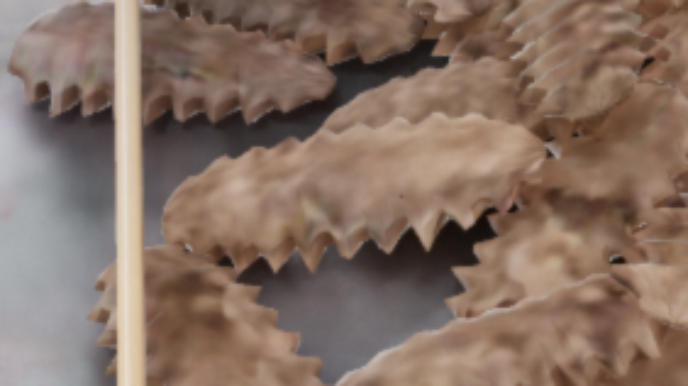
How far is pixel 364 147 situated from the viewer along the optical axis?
0.687 ft

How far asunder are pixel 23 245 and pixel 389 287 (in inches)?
1.79

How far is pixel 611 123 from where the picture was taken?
20.9 centimetres

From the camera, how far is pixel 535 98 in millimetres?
204

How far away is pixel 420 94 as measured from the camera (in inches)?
8.63

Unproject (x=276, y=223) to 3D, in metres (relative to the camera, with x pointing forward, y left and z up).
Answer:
(0.208, 0.008, -0.004)

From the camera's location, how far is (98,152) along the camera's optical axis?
0.751ft

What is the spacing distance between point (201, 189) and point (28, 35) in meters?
0.040

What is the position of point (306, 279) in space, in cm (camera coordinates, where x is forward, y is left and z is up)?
(21.0, 0.4, -1.0)

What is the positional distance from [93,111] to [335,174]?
0.130 ft

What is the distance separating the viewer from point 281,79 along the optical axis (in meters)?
0.229

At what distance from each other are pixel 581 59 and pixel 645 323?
0.037 m

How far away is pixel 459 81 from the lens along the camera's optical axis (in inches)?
8.60

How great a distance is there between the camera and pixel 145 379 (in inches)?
7.44

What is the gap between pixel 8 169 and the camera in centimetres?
22.8

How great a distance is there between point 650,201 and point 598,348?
29 mm

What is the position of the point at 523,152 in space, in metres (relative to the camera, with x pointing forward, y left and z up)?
(0.203, -0.021, 0.005)

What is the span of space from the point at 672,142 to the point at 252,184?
0.050m
